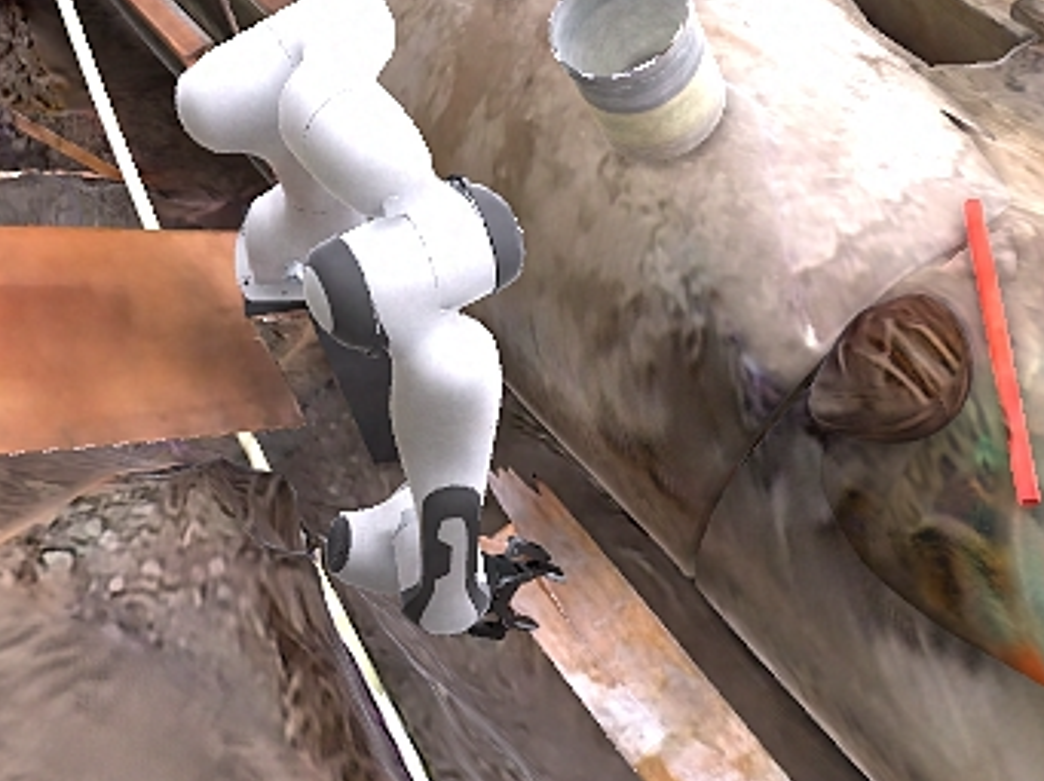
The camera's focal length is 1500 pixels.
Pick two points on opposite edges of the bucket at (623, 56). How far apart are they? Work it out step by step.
Physical size ≈ 16.0 cm
Edges: (579, 90), (700, 29)
Size in pixels = √((700 − 579)² + (90 − 29)²) = 136 px
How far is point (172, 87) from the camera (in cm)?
278.0
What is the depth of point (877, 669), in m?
1.75
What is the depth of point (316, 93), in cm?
147.7
